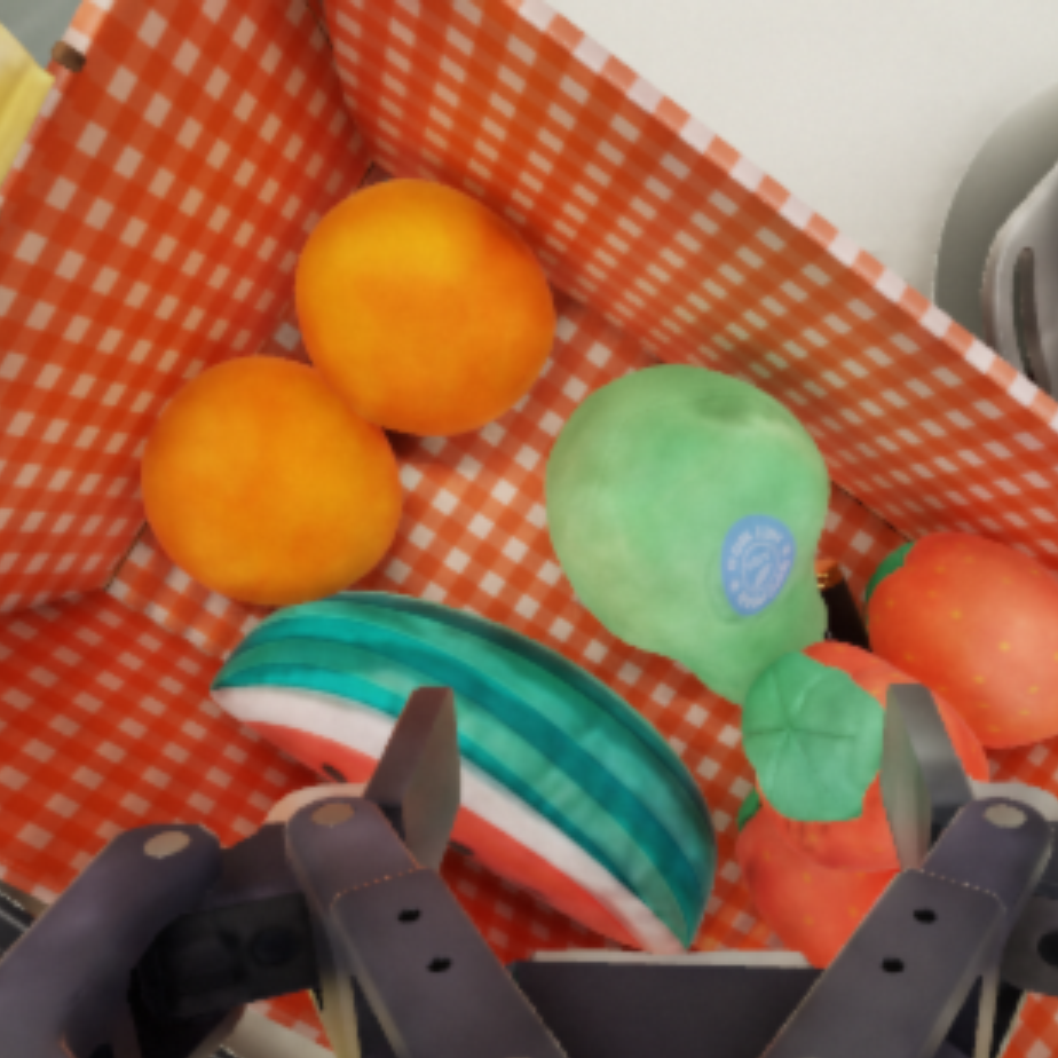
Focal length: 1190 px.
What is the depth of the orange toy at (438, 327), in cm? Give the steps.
Real size ~ 5.6 cm
Edge pixels: (326, 214), (514, 403)
Size in the image = sqrt((514 - 326)**2 + (403 - 214)**2) = 267 px
Distance from the camera = focal length * real size / size in the image = 1190 * 5.6 / 267 = 25.0 cm
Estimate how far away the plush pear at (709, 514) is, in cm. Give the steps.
Real size ~ 6.0 cm
Edge pixels: (601, 623), (799, 424)
Size in the image = sqrt((799 - 601)**2 + (623 - 424)**2) = 281 px
Distance from the camera = focal length * real size / size in the image = 1190 * 6.0 / 281 = 25.4 cm
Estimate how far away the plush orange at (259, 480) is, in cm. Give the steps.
Real size ~ 5.5 cm
Edge pixels: (171, 401), (363, 573)
Size in the image = sqrt((363 - 171)**2 + (573 - 401)**2) = 258 px
Distance from the camera = focal length * real size / size in the image = 1190 * 5.5 / 258 = 25.4 cm
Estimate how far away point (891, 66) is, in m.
0.30
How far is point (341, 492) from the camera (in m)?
0.26
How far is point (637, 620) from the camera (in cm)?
24.7
